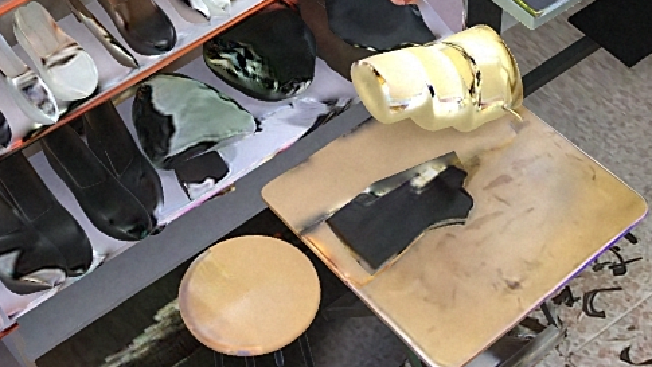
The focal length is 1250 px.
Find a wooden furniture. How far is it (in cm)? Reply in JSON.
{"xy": [503, 239], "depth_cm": 256.9}
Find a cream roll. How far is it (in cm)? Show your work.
Position in the image: (432, 82)
Edge pixels: (369, 112), (517, 68)
Span in pixels = √((517 - 369)² + (112 - 68)²) = 154 px
Actual span ≈ 34.2 cm
Distance from the camera = focal length × actual span / span in pixels = 1250 × 34.2 / 154 = 277.6 cm
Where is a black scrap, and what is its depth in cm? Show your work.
Position in the image: (371, 215)
Edge pixels: (344, 245), (467, 172)
Span in pixels = √((467 - 344)² + (245 - 172)²) = 143 px
Actual span ≈ 31.8 cm
Distance from the camera = focal length × actual span / span in pixels = 1250 × 31.8 / 143 = 278.0 cm
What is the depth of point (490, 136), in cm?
272.8
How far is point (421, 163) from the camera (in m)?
2.699
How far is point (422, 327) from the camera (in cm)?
246.0
